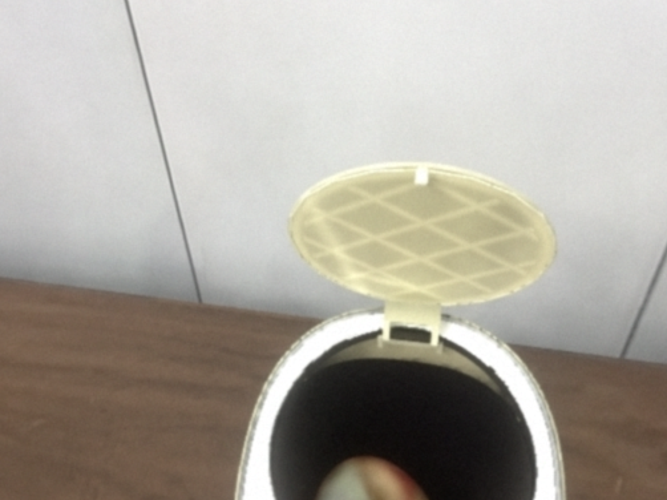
> How far is point (1, 165) from where the picture was taken?
57.3 cm
> If I drew a straight line from the cream colored bin at (374, 222) to point (444, 315), how long would it be?
7.7 cm
> Figure out whether the cream colored bin at (374, 222) or point (235, 282) is nearer the camera.
The cream colored bin at (374, 222)
> Is point (176, 384) nearer the camera than point (444, 315), or is it the reverse?
Point (444, 315)
> which one is more distant point (383, 265) or point (28, 471)
Point (28, 471)
